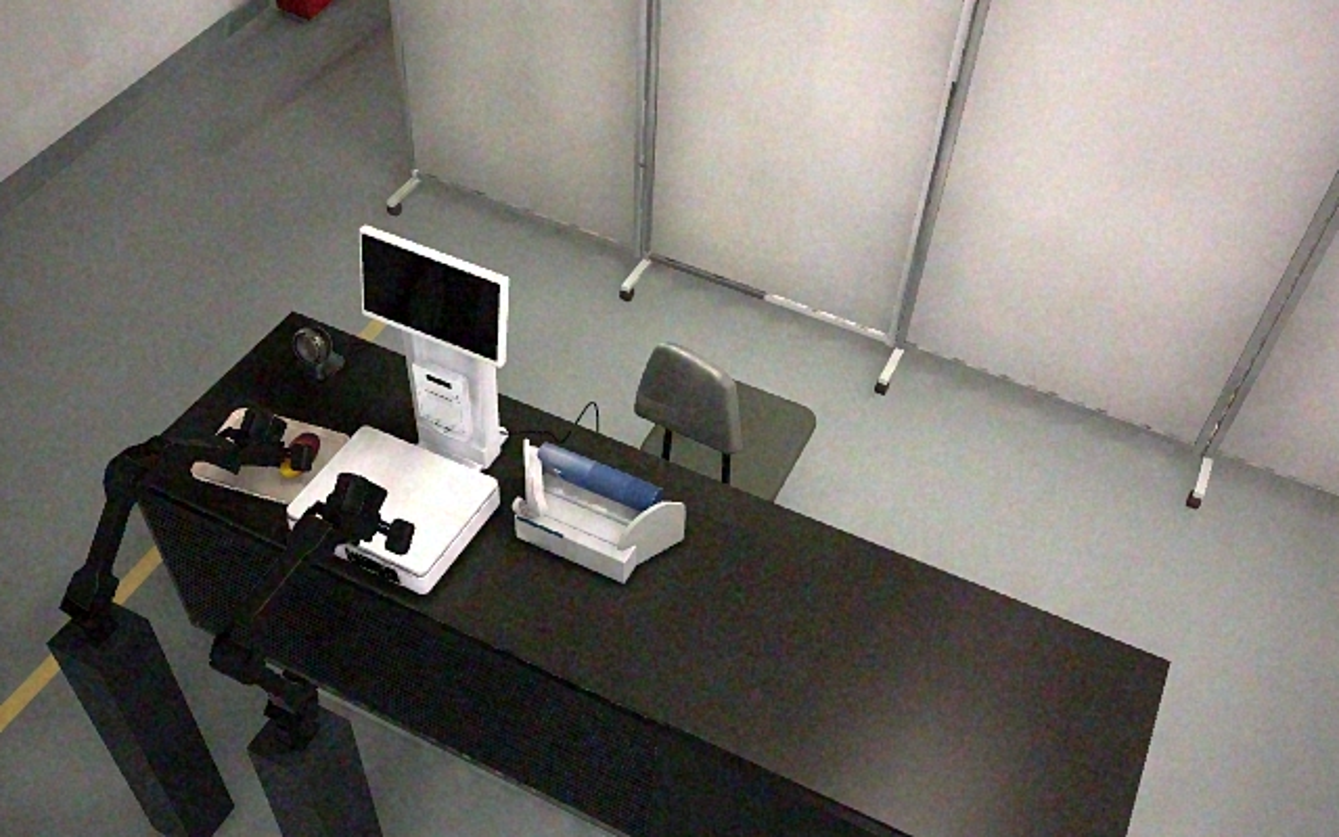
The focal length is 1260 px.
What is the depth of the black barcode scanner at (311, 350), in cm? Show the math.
True span: about 13.5 cm
Endpoints: (296, 333), (332, 374)
Span in the image = sqrt((332 - 296)^2 + (374 - 333)^2) = 55 px
Distance = focal length * true span / span in the image = 1260 * 13.5 / 55 = 309.3 cm
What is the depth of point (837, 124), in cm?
390.6
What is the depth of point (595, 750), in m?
2.779
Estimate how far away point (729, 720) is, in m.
2.548
